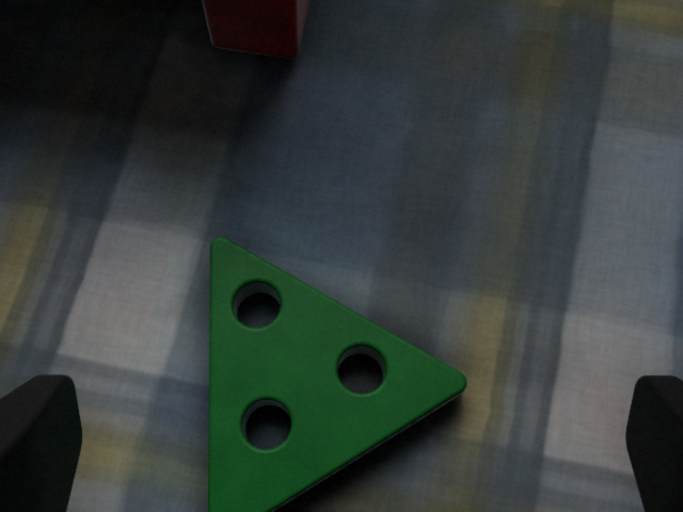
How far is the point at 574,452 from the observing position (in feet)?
0.48

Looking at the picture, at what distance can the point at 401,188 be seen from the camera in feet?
0.53

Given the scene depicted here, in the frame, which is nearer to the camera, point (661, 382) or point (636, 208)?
point (661, 382)

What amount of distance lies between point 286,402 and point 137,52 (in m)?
0.08

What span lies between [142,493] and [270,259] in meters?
0.05

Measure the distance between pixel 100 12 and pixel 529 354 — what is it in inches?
4.43

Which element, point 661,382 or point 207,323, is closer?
point 661,382

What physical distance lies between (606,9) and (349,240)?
76 millimetres

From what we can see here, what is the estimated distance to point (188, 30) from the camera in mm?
172

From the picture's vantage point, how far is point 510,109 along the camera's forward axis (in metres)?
0.17

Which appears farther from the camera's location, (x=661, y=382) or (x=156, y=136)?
(x=156, y=136)

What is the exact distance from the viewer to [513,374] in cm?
15.1

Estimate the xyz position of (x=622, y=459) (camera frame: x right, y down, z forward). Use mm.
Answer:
(50, 36, 146)

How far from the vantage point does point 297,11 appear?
155 mm

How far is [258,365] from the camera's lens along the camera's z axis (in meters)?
0.14

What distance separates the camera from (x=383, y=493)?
143 millimetres

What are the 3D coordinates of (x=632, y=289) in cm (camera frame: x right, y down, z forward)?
(5.5, 0.6, 15.6)
